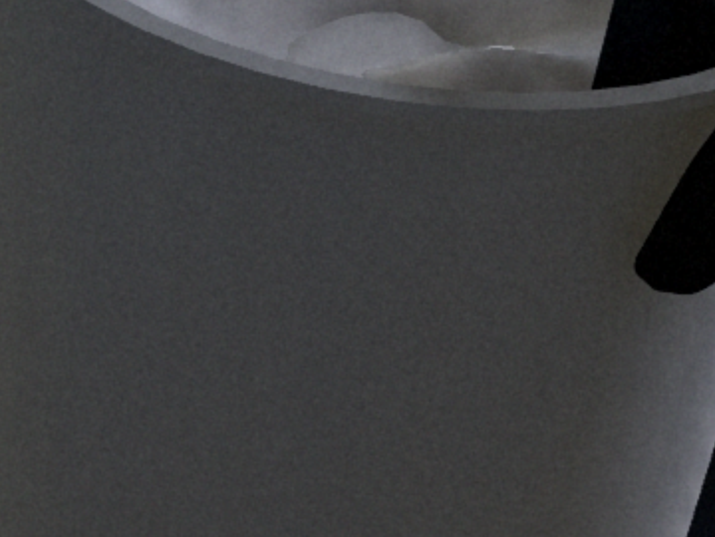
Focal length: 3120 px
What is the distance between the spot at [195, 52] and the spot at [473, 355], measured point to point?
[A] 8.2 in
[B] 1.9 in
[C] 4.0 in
B
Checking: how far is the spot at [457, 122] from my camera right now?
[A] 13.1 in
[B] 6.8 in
A
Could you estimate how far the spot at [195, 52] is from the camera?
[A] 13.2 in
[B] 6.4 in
A
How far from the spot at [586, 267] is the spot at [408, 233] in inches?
0.9 in
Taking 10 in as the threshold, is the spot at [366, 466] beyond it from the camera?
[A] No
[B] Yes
B
